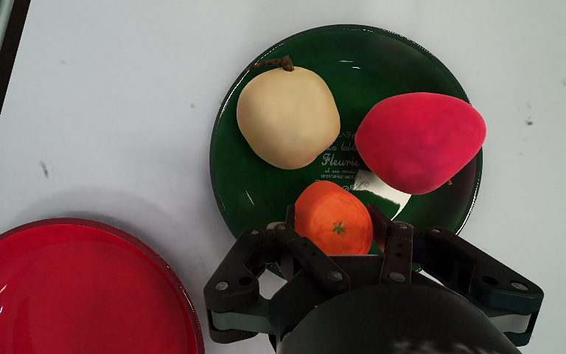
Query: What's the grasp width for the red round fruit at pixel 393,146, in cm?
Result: It measures about 7.1 cm.
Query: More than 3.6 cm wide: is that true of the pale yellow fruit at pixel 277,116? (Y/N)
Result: Y.
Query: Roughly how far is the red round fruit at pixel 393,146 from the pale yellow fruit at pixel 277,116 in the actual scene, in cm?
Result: approx 8.2 cm
